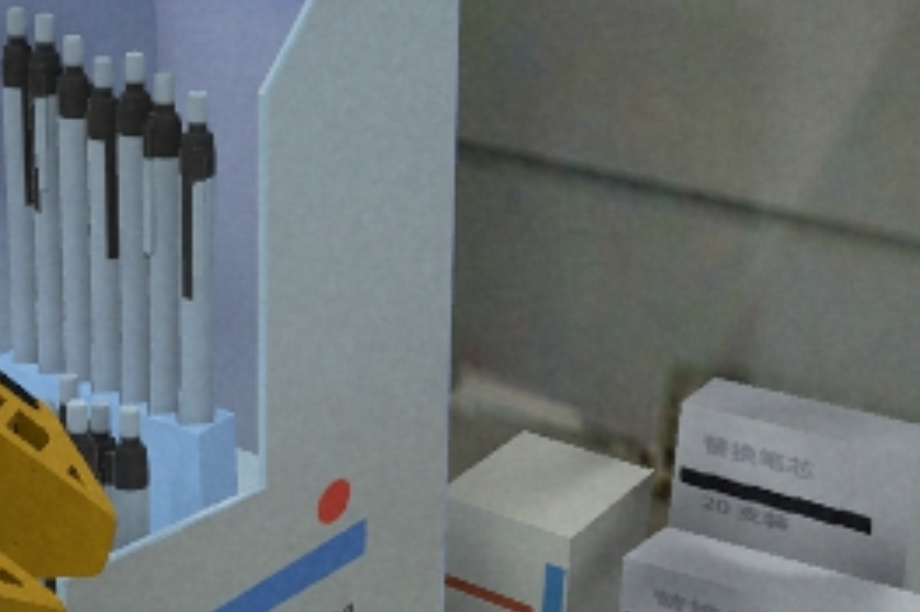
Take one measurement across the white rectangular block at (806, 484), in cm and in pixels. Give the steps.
True span ≈ 6.5 cm
Edge pixels: (789, 558), (826, 402)
Span in the image = sqrt((826 - 789)^2 + (558 - 402)^2) = 160 px
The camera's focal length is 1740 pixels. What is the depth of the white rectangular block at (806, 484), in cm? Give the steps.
Depth = focal length * true span / span in the image = 1740 * 6.5 / 160 = 70.7 cm
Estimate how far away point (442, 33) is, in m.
0.516
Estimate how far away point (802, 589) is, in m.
0.678
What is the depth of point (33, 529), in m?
0.371
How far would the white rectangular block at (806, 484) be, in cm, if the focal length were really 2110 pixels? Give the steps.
Depth = focal length * true span / span in the image = 2110 * 6.5 / 160 = 85.7 cm
